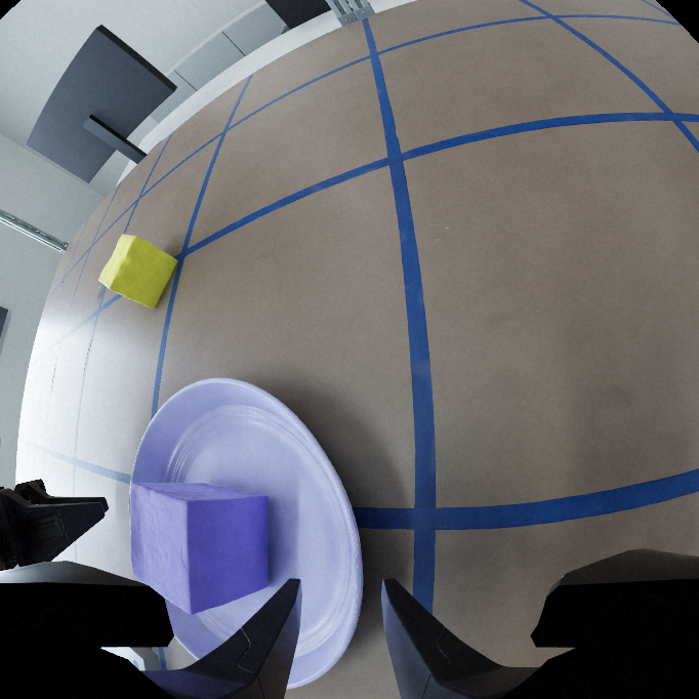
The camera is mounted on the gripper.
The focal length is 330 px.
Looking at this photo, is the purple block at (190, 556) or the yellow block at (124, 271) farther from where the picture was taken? Comparing how far the purple block at (190, 556) and the yellow block at (124, 271) are from the camera, the farther is the yellow block.
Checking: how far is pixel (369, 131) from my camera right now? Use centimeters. The camera is separated from pixel (369, 131) by 24.4 centimetres.
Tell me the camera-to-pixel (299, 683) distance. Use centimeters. Pixel (299, 683) is at a depth of 10.4 centimetres.
